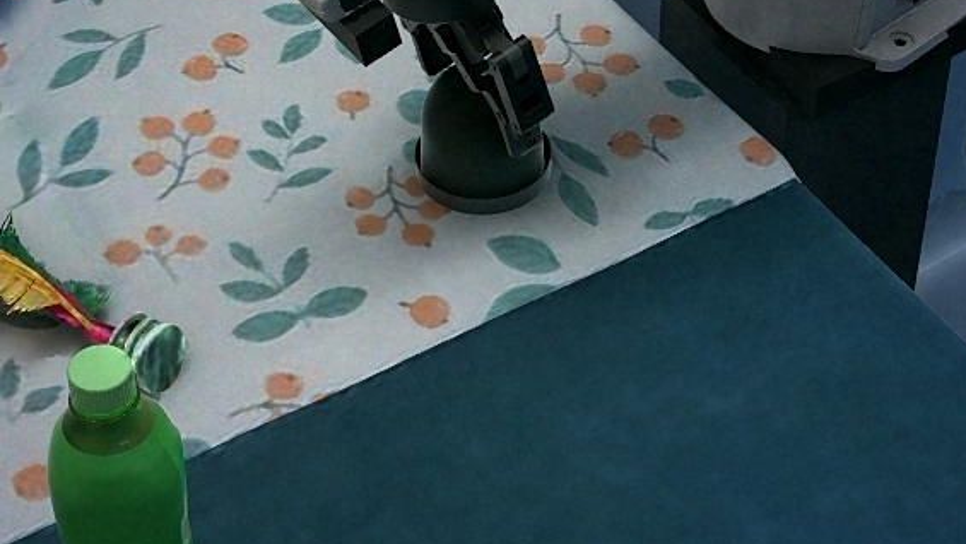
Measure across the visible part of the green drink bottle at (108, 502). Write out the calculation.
True span ≈ 6.1 cm
Opposite edges: (53, 510), (186, 492)
Apparent span = √((186 − 53)² + (510 − 492)²) = 134 px
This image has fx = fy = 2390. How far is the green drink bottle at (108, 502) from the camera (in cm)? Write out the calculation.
Distance from the camera = focal length × true span / apparent span = 2390 × 6.1 / 134 = 108.8 cm
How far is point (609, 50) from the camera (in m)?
1.56
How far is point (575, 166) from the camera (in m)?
1.49
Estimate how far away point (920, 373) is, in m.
1.36
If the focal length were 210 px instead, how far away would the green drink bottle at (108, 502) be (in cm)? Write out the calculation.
Distance from the camera = focal length × true span / apparent span = 210 × 6.1 / 134 = 9.6 cm
